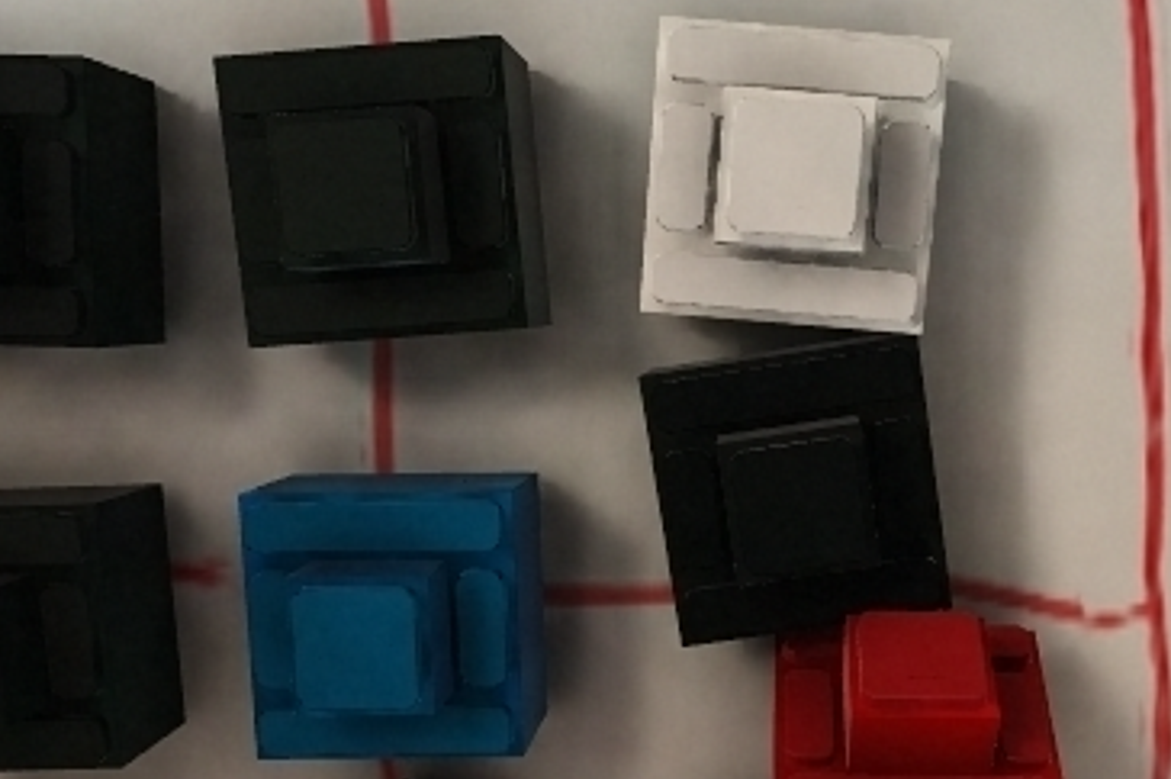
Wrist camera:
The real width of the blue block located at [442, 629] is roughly 0.035 m.
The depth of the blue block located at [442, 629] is 0.167 m.
